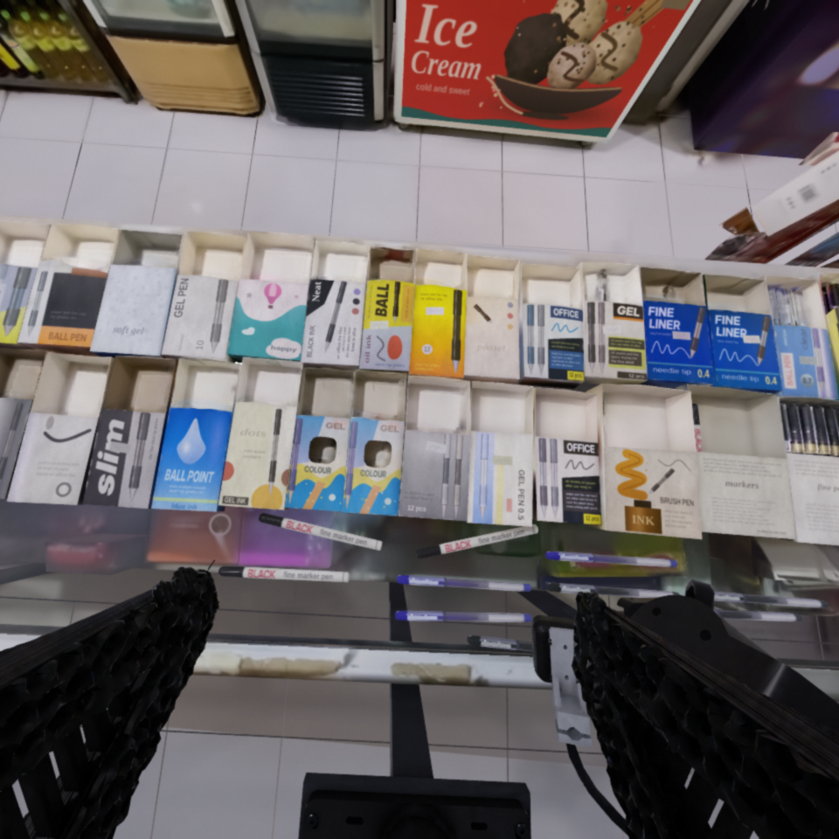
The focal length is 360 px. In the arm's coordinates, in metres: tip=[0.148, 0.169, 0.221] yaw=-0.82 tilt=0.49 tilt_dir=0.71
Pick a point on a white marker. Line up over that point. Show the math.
White marker: pixel (326, 577)
Where the gripper would land: (388, 517)
Error right in the picture ≈ -0.059 m
Error up in the picture ≈ -0.062 m
Picture right, in the arm's axes = (cos(yaw), sin(yaw)) = (cos(-0.82), sin(-0.82)) = (0.682, -0.731)
Picture up, in the arm's axes = (-sin(yaw), cos(yaw)) = (0.731, 0.682)
Move = error right × picture right + error up × picture up = -0.059 × (0.682, -0.731) + (-0.062) × (0.731, 0.682) = (-0.086, 0.001) m
New position = tip + move = (0.148, 0.169) + (-0.086, 0.001) = (0.062, 0.170) m
Distance to move = √((-0.086)² + 0.001²) = 0.086 m
Lined up to begin with (within 0.02 m)? 0.086 ≥ 0.02, so no
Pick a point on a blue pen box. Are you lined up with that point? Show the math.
Blue pen box: pixel (208, 427)
Where the gripper would land: (388, 517)
Error right in the picture ≈ -0.197 m
Error up in the picture ≈ 0.083 m
Picture right, in the arm's axes = (cos(yaw), sin(yaw)) = (cos(-0.82), sin(-0.82)) = (0.682, -0.731)
Picture up, in the arm's axes = (-sin(yaw), cos(yaw)) = (0.731, 0.682)
Move = error right × picture right + error up × picture up = -0.197 × (0.682, -0.731) + 0.083 × (0.731, 0.682) = (-0.074, 0.201) m
New position = tip + move = (0.148, 0.169) + (-0.074, 0.201) = (0.074, 0.370) m
Distance to move = √((-0.074)² + 0.201²) = 0.214 m
Lined up (within 0.02 m)? 0.214 ≥ 0.02, so no
